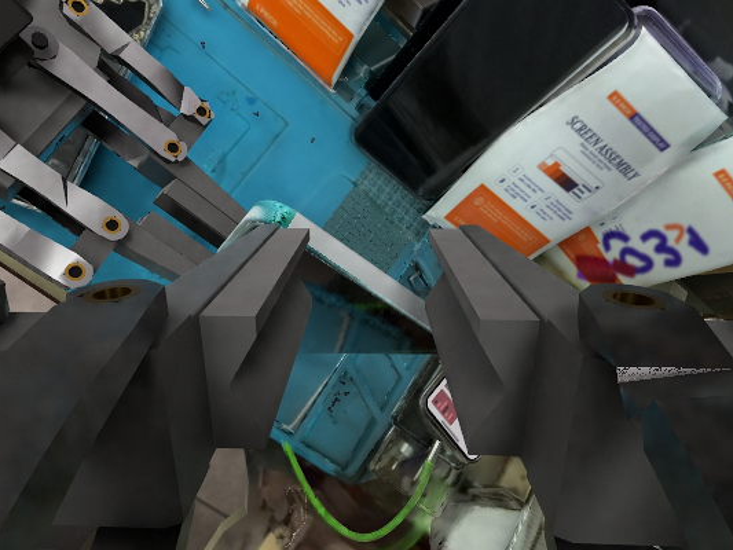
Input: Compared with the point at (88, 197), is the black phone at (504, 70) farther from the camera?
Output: Yes
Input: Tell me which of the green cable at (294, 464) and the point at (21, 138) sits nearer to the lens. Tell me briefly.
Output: Pretty sure it's the point at (21, 138).
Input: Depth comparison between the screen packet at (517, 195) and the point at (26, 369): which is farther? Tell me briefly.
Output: That's the screen packet at (517, 195).
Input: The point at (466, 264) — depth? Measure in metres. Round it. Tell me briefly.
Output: 0.08 metres or so.
